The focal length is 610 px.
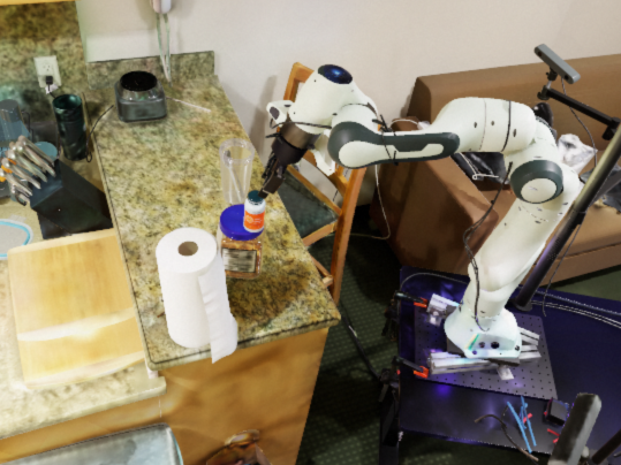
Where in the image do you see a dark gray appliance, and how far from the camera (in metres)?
(145,92), 2.018 metres

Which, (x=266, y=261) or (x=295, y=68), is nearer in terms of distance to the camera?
(x=266, y=261)

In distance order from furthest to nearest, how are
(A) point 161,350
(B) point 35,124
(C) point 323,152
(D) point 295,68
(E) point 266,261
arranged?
1. (D) point 295,68
2. (B) point 35,124
3. (E) point 266,261
4. (A) point 161,350
5. (C) point 323,152

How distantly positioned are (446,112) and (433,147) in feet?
0.273

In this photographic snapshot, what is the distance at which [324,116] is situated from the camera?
125.4cm

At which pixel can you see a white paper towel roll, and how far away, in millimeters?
[188, 275], 1279 millimeters

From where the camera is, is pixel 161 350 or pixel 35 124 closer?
pixel 161 350

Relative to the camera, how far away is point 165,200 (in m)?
1.820

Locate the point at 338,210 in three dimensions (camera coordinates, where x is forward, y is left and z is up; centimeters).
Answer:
(242.1, -10.9, 8.9)

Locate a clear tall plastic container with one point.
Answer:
(236, 167)

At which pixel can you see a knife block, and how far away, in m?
(54, 204), 1.695 m

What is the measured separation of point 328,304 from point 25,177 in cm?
89.5

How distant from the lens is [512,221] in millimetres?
1454

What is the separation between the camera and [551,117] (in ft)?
9.374

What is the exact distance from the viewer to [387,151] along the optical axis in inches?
47.50

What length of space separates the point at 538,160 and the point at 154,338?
0.959 m

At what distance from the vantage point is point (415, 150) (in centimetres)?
121.6

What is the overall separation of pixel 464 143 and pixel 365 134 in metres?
0.211

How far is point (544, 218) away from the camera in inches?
54.75

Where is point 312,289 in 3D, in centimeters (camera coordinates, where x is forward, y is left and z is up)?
(164.6, -0.6, -15.3)

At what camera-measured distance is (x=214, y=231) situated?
5.753 ft
